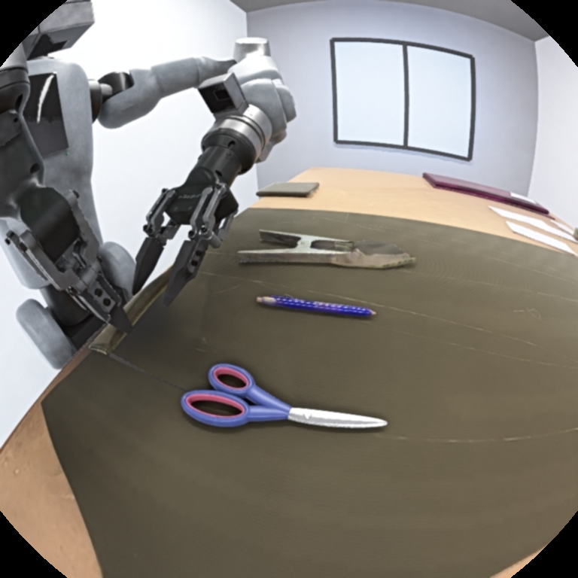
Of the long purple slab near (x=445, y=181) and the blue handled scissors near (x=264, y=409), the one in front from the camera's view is the blue handled scissors.
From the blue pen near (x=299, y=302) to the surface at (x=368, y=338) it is 9.6 cm.
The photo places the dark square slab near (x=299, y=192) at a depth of 78.2 cm.
